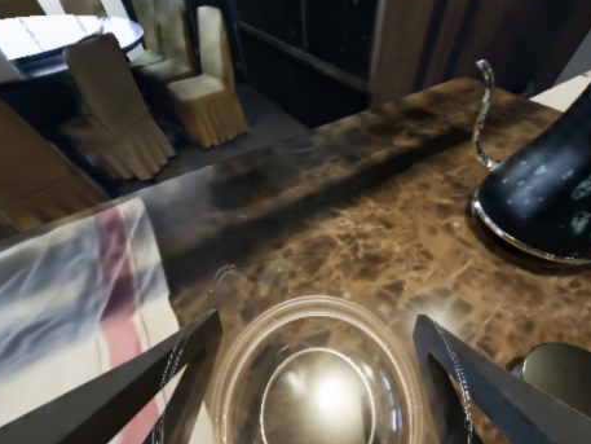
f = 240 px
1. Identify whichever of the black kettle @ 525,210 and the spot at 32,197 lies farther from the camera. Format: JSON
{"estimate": "spot at 32,197"}
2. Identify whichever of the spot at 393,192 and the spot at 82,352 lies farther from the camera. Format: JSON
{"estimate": "spot at 393,192"}
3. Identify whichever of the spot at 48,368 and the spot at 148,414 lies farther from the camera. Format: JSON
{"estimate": "spot at 48,368"}
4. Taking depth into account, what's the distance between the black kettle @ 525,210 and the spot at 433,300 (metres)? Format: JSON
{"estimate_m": 0.141}
